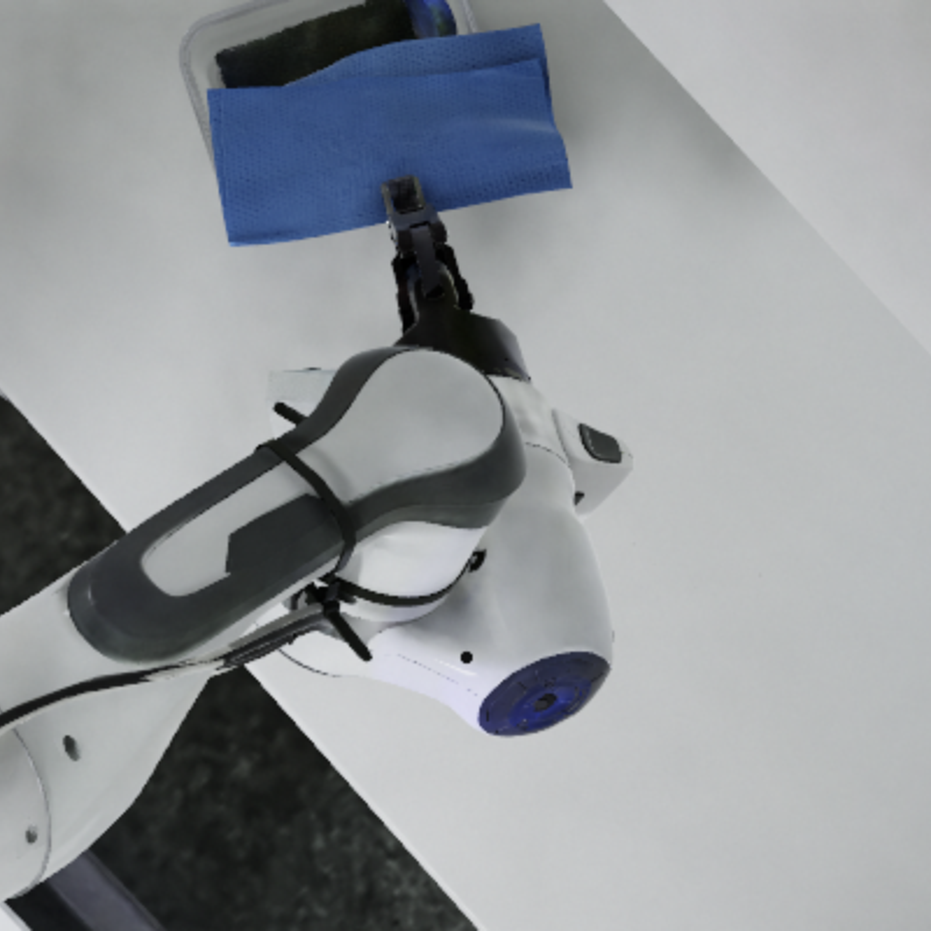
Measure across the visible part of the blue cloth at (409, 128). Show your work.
True span ≈ 19.8 cm
Edge pixels: (214, 167), (551, 101)
Span in pixels = √((551 − 214)² + (167 − 101)²) = 343 px
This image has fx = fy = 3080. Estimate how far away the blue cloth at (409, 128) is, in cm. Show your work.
Depth = focal length × true span ÷ span in pixels = 3080 × 19.8 ÷ 343 = 177.8 cm
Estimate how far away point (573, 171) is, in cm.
183.2
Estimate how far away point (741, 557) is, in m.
1.815
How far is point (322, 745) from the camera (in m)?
1.816
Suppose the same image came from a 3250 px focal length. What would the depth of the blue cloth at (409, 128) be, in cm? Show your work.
Depth = focal length × true span ÷ span in pixels = 3250 × 19.8 ÷ 343 = 187.6 cm
